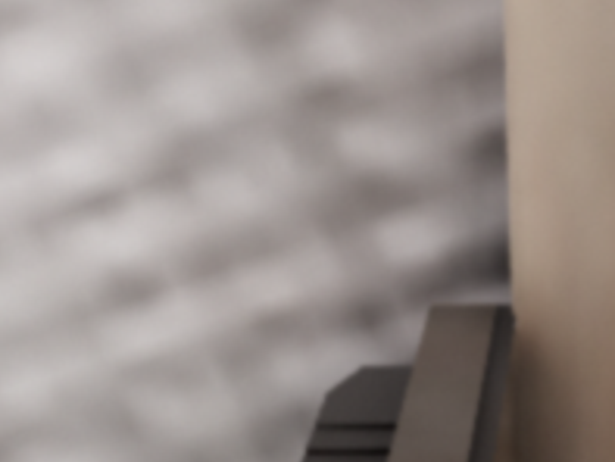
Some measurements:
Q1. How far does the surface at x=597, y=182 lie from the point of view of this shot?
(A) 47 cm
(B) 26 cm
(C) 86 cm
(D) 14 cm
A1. D

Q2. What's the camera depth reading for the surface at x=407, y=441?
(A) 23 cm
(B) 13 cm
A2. B

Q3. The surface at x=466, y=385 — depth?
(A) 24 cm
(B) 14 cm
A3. B

